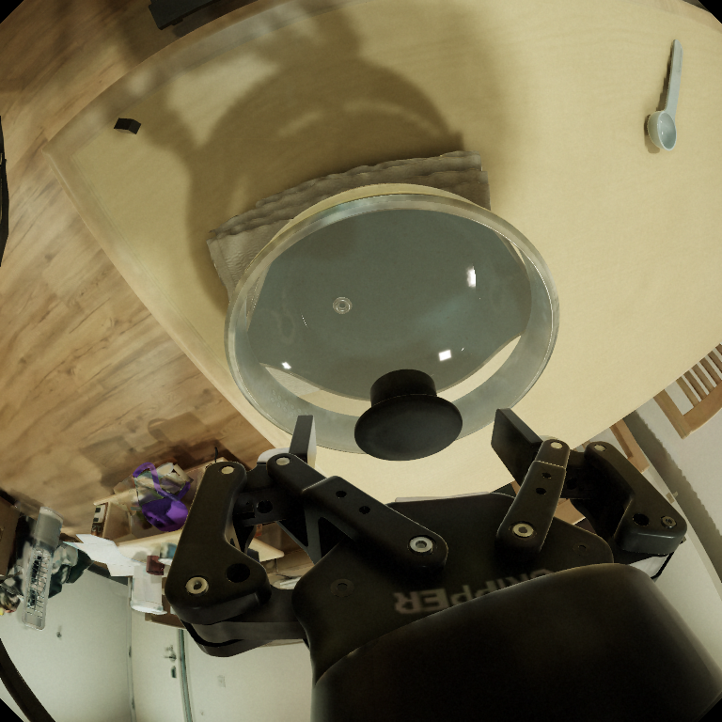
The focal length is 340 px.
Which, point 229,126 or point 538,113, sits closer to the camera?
point 229,126

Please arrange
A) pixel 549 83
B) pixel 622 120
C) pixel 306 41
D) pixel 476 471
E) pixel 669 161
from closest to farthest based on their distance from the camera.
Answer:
pixel 306 41, pixel 549 83, pixel 622 120, pixel 669 161, pixel 476 471

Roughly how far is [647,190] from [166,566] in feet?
7.256

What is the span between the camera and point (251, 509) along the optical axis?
10.2 centimetres

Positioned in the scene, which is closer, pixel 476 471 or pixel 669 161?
pixel 669 161

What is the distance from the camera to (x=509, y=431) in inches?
5.50

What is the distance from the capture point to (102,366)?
1074mm

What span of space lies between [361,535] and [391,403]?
0.081 meters

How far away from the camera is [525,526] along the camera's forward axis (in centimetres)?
6.9

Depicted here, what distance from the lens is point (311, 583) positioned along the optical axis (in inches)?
2.47

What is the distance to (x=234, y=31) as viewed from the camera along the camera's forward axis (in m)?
0.124

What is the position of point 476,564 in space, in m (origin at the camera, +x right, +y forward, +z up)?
(0.027, 0.066, -0.047)

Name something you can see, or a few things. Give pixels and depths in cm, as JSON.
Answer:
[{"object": "light blue spoon", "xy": [665, 129], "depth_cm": 18.8}, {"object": "clear glass lid", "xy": [425, 363], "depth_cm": 17.3}]

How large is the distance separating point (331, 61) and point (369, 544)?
0.787 ft

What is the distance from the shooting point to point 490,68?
16.3cm

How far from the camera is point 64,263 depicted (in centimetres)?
79.2

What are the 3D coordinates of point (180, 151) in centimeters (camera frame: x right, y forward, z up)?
(-11.4, 16.6, 13.2)

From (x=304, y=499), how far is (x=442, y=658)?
66mm
